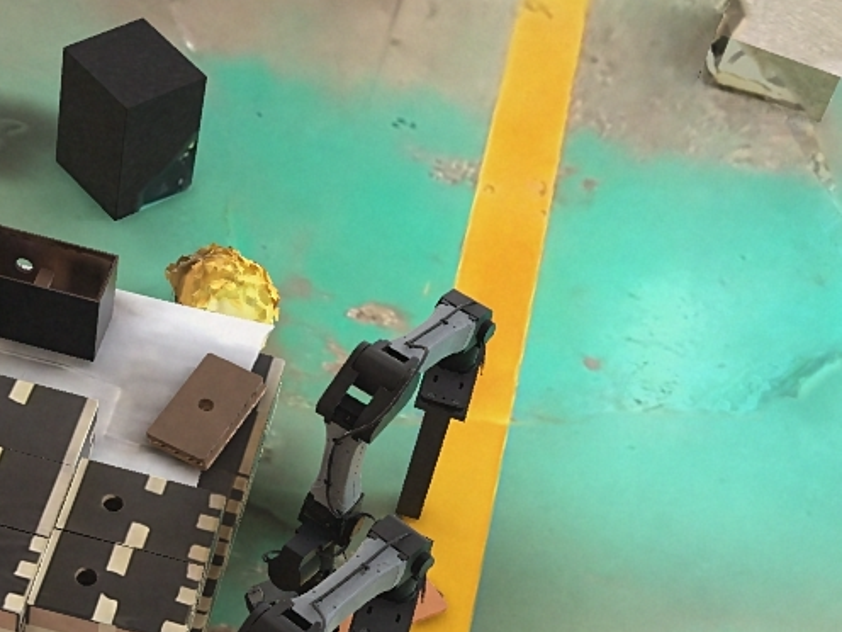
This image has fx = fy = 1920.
**Question:** teleop here, will the black box at (116,116) fit between the pads at 10 cm open?
**Answer:** No

**Question:** Let me check the distance from the panel at (187,422) to the black box at (116,116). Answer in cm.
**Answer:** 77 cm

**Question:** which one closer to camera, the black box at (116,116) or the panel at (187,422)?
**Answer:** The panel

